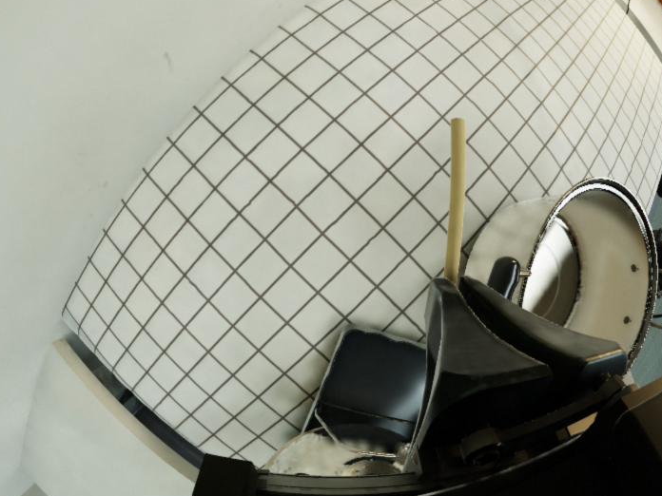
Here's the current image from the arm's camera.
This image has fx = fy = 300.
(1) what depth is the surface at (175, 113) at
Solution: 27.9 cm
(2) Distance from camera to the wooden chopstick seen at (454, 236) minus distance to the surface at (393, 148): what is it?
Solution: -19.1 cm
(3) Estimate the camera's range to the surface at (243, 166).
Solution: 30.2 cm
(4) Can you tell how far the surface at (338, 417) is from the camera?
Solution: 31.5 cm
